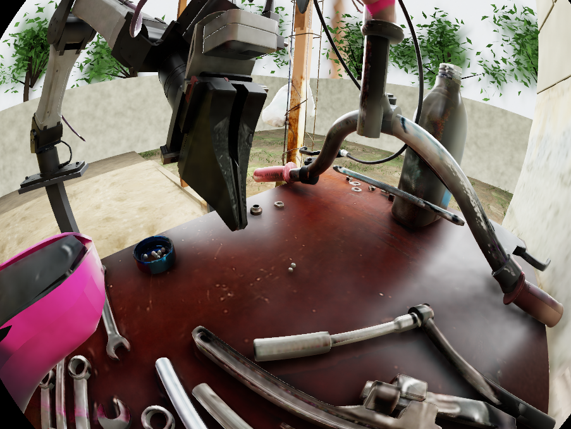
What distance separates the blue round container @ (155,264) from the camera? In cm, please. About 18.7 cm.
Distance of the grey metal rod @ (226,418) from the lens? In cm, please. That's 8.9 cm.
How far away from the viewer does the socket wrench @ (293,348) sit? In cm, please. Approximately 12.9 cm.
I want to know how far the socket wrench @ (293,348) is from the open end wrench @ (110,324). In cm, please. My estimate is 13.9 cm.
